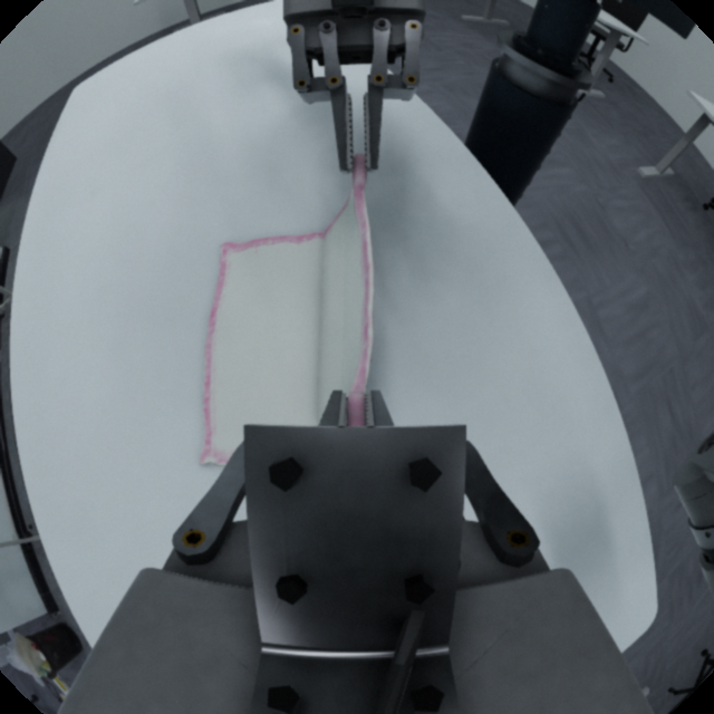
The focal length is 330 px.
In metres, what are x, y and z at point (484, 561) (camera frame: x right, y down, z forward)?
(0.029, 0.047, 0.061)

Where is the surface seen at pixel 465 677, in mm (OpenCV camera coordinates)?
(16, 47, 30)

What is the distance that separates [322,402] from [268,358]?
0.068 meters

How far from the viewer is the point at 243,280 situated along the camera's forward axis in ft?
0.999

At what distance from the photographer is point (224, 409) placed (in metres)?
0.276

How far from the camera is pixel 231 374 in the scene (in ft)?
0.929

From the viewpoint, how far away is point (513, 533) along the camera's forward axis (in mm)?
63

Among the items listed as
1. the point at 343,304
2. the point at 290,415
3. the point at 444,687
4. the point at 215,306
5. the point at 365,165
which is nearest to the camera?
the point at 444,687

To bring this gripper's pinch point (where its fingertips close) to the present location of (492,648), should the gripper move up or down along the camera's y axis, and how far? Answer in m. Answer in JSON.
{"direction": "down", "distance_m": 0.017}

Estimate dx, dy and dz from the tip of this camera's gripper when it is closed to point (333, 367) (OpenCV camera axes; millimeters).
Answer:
(-18, -21, 85)

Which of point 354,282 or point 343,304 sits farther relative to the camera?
point 343,304

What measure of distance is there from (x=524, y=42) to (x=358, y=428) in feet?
1.843

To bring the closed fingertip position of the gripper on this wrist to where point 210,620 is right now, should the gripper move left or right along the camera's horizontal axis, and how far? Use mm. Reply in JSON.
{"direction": "left", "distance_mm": 25}

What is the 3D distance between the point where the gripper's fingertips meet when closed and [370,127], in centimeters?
17.2

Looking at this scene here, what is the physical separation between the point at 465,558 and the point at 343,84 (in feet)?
0.784

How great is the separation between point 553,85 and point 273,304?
0.491m

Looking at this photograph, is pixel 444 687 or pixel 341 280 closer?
pixel 444 687

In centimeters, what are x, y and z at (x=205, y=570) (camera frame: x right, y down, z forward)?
(-3.4, 4.8, 5.7)

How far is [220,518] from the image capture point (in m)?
0.069

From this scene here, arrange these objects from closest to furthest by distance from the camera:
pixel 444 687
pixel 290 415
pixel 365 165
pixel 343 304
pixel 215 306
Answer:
pixel 444 687, pixel 365 165, pixel 343 304, pixel 290 415, pixel 215 306

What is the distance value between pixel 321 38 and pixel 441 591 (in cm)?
25.5

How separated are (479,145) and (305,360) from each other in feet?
1.630

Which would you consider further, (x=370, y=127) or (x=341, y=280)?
(x=341, y=280)

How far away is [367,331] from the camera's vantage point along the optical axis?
187 mm

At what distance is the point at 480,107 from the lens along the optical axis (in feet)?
1.364

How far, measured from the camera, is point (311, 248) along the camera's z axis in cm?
31.2

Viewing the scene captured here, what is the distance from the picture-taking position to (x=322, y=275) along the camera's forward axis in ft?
0.979
